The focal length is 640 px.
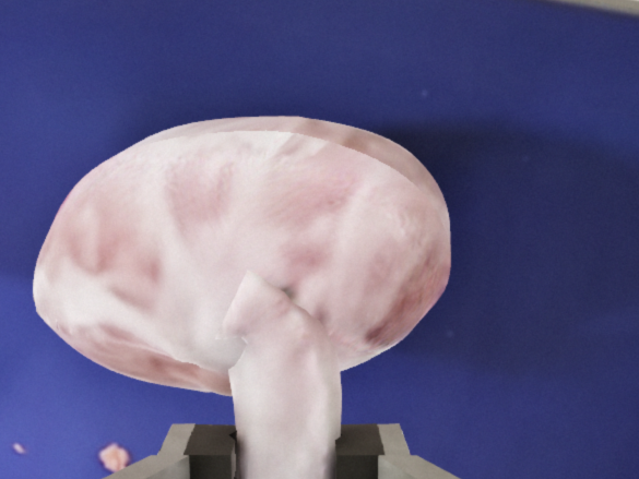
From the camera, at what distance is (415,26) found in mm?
197

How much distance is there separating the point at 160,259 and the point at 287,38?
3.66 inches

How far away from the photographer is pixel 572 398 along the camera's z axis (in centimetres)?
21.7

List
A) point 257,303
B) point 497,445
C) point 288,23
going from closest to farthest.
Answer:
point 257,303, point 288,23, point 497,445

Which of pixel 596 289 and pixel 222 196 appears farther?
pixel 596 289

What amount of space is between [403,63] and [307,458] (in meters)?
0.125

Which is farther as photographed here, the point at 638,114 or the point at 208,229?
the point at 638,114

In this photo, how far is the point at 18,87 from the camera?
0.653ft

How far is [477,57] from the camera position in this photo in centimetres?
19.8

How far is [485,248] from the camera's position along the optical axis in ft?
0.684

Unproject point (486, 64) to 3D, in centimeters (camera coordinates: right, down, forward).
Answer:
(5.2, -5.4, 19.9)

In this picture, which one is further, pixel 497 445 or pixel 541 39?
pixel 497 445

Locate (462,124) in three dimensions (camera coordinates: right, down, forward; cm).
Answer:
(4.5, -3.6, 20.2)

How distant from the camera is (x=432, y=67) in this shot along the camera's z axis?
199 mm

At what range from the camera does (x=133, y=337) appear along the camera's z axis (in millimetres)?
145

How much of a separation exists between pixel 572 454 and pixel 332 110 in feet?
0.468

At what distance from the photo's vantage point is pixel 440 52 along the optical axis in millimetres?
198

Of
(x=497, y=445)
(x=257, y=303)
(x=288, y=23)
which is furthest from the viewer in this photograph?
(x=497, y=445)

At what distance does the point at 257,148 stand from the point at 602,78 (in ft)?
0.397

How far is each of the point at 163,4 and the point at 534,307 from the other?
0.153m

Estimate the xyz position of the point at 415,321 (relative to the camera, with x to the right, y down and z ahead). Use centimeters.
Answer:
(2.2, 1.8, 14.3)

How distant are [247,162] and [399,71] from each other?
81mm

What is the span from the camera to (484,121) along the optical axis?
7.94 inches
